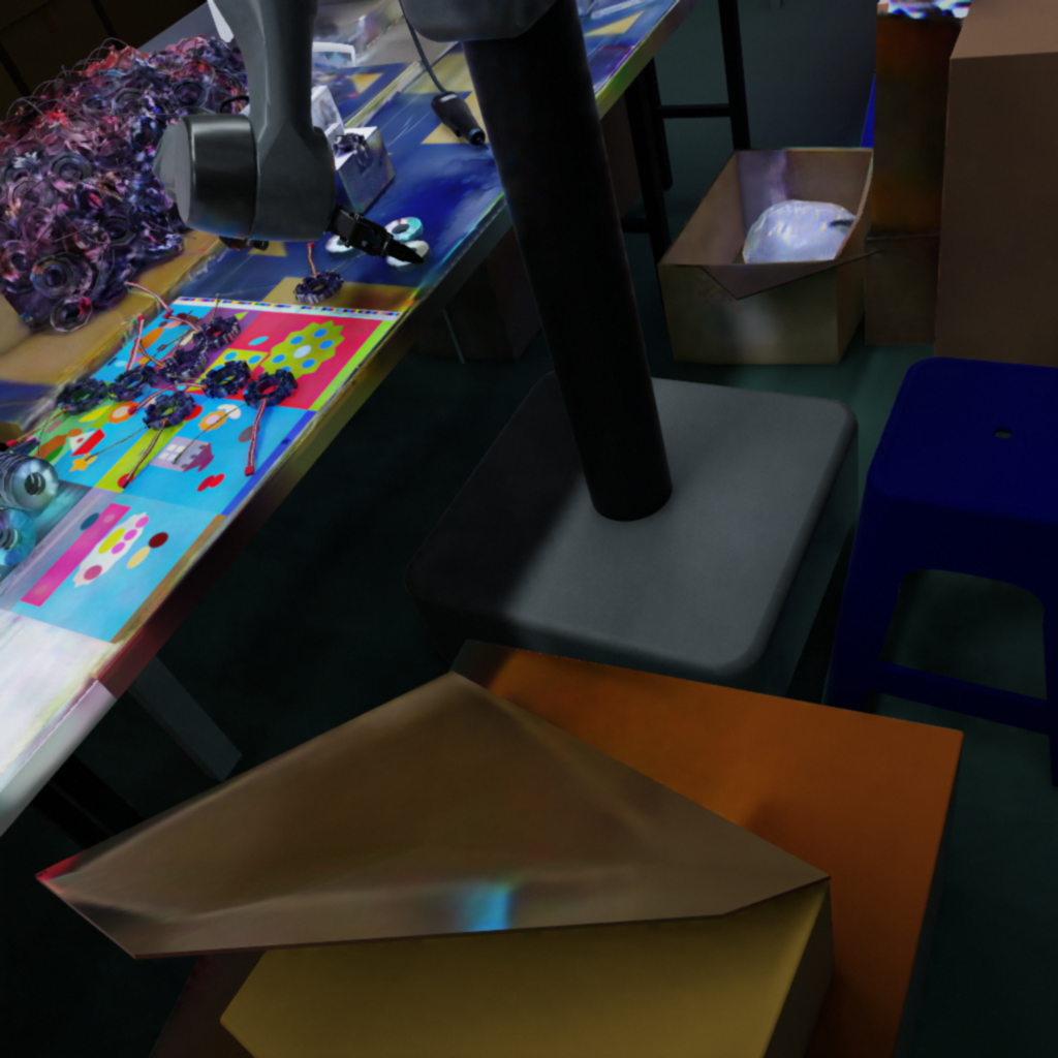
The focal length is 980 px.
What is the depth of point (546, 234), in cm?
115.7
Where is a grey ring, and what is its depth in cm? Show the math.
Pixel: (42, 500)
Edge pixels: (32, 456), (32, 510)
Span in the image = 510 - 456 = 54 px
Actual span ≈ 6.0 cm
Depth = focal length × actual span / span in the image = 980 × 6.0 / 54 = 108.9 cm
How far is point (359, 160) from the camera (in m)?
1.402
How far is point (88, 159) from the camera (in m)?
1.444
